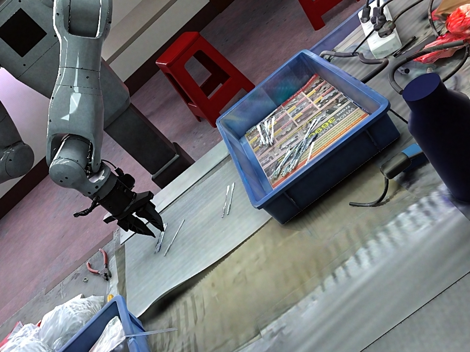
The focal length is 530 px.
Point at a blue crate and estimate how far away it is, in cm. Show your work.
Pixel: (313, 176)
Edge pixels: (240, 177), (364, 83)
Apparent span = sqrt((364 - 240)^2 + (177 - 83)^2) = 156 px
True span: about 29.8 cm
Distance = focal length * true span / apparent span = 530 * 29.8 / 156 = 101.2 cm
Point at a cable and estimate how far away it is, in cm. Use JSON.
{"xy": [440, 47], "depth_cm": 96.9}
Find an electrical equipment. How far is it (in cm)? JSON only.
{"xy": [380, 19], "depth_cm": 117.0}
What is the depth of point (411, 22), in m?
1.191
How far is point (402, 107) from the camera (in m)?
1.001
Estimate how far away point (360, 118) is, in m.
1.046
